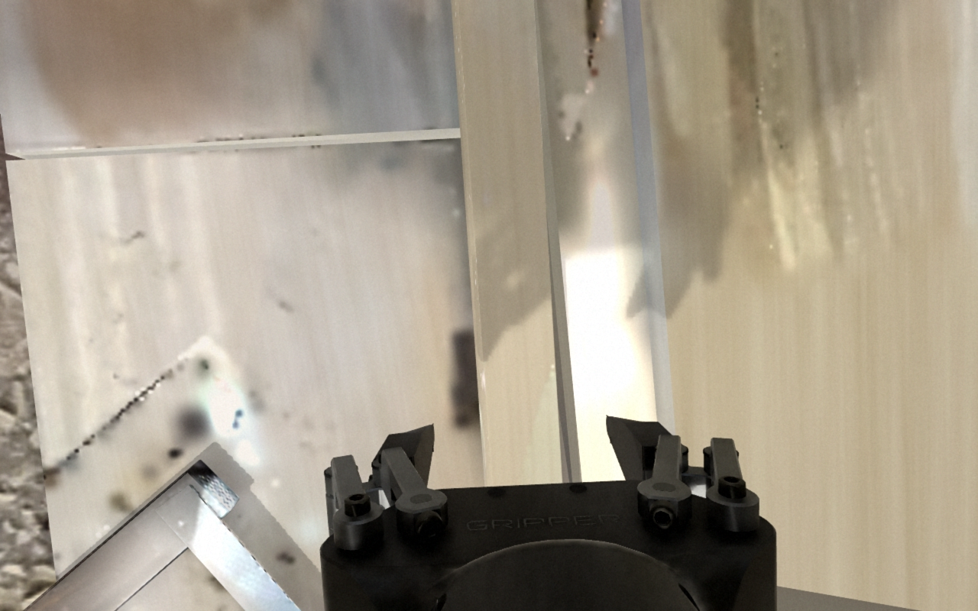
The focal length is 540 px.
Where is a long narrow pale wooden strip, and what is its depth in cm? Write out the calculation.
Pixel: (500, 289)
Endpoints: (467, 243), (547, 239)
Apparent size = √((547 - 467)² + (243 - 239)²) = 80 px
Real size ≈ 4.1 cm
Distance = focal length × real size / apparent size = 540 × 4.1 / 80 = 27.7 cm
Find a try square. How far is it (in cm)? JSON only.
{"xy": [196, 526], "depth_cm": 25.0}
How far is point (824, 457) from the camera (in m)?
0.296
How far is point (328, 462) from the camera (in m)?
0.274
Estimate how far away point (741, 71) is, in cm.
27.6
